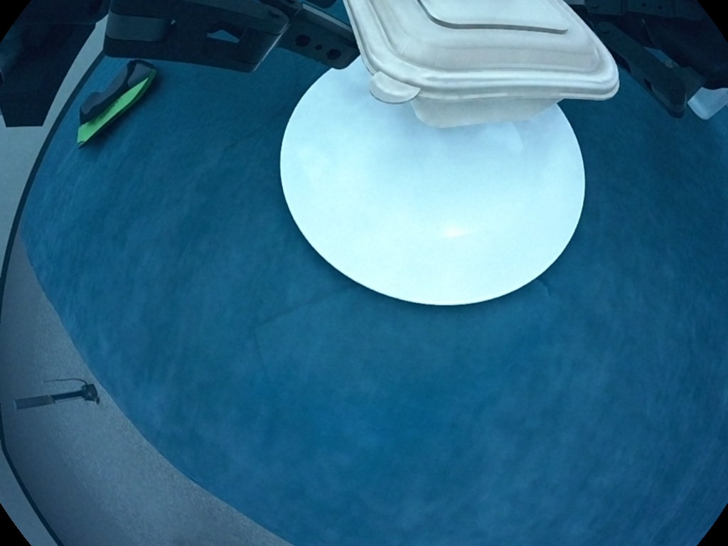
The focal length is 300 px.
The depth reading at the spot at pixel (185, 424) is 178 mm.
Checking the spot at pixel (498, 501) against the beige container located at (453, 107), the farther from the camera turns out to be the spot at pixel (498, 501).
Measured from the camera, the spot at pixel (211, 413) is 176 mm away.
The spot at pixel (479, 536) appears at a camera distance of 137 mm.
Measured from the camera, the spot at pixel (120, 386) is 192 mm away.
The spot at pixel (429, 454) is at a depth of 154 mm.
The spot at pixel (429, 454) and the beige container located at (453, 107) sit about 188 mm from each other.
